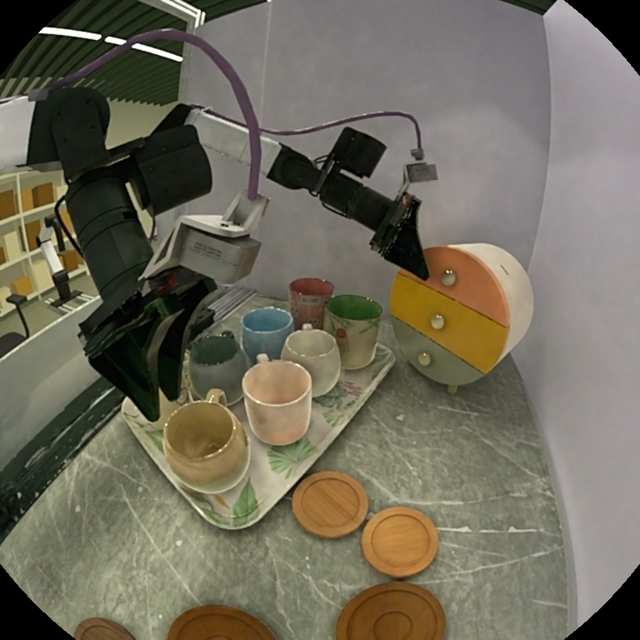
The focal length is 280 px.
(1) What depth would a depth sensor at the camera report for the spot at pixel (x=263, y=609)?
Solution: From where the picture was taken, the spot at pixel (x=263, y=609) is about 0.162 m away.
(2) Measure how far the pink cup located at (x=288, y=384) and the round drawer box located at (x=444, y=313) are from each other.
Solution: The Euclidean distance from the pink cup located at (x=288, y=384) to the round drawer box located at (x=444, y=313) measures 0.270 m.
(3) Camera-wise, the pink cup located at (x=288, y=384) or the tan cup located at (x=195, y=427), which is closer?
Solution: Between the pink cup located at (x=288, y=384) and the tan cup located at (x=195, y=427), the lens is nearest to the tan cup.
